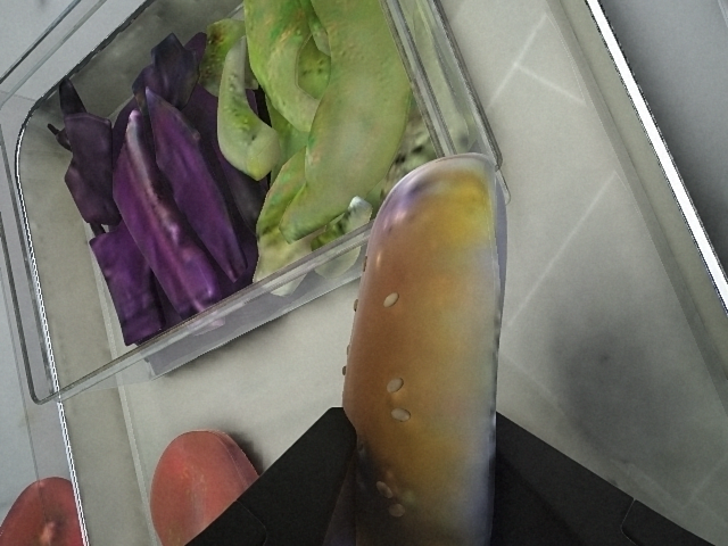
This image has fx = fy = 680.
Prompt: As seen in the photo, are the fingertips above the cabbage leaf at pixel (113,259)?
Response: No

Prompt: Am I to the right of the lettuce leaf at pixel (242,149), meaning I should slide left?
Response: Yes

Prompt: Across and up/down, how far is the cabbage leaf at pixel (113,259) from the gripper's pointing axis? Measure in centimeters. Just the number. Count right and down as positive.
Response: -10.6, 2.0

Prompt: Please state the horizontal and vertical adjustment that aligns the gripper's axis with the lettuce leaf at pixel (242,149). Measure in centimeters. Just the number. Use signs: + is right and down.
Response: -4.7, -2.8

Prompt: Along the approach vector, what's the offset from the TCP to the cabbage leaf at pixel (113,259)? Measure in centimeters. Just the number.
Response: 17.3

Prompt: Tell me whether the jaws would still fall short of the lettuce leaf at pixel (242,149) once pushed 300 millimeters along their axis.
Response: No

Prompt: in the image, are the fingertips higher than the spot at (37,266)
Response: No

